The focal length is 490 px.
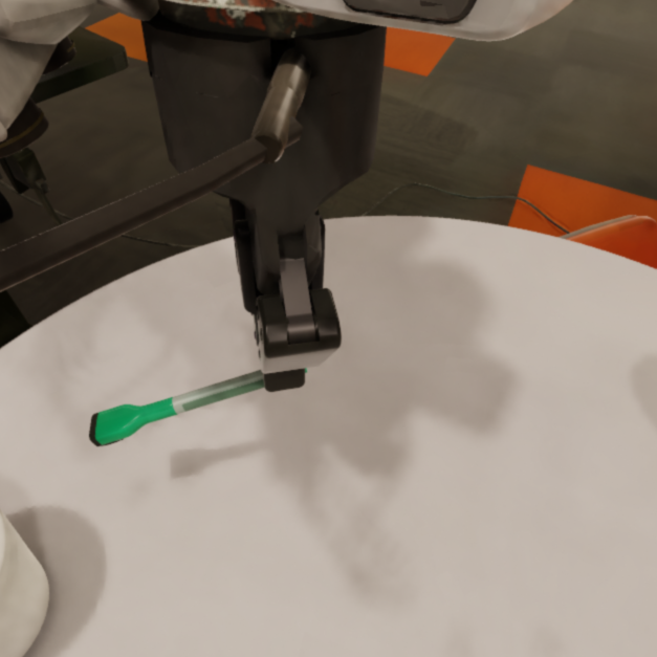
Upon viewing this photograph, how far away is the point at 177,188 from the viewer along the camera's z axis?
0.281ft

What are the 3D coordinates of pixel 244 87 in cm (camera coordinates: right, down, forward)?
(-2.3, -6.5, 13.4)

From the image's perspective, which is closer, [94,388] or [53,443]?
[53,443]

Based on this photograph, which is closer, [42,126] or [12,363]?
[42,126]

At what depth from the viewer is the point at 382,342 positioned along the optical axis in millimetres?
443

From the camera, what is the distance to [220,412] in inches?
15.26

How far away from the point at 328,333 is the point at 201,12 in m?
0.099

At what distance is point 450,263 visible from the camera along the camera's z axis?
51.7cm

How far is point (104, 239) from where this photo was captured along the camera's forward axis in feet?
0.255

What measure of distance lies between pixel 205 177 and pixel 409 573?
304 mm

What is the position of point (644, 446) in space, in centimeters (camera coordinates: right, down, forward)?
(25.0, 9.4, 38.8)

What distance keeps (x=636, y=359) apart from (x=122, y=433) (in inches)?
16.97

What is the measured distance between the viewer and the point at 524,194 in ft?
6.337

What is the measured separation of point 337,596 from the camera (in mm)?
308

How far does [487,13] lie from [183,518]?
330mm

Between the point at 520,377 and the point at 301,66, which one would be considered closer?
the point at 301,66

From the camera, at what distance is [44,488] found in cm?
34.1

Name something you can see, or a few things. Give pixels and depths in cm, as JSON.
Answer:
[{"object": "green marker", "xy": [205, 397], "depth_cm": 26.8}]
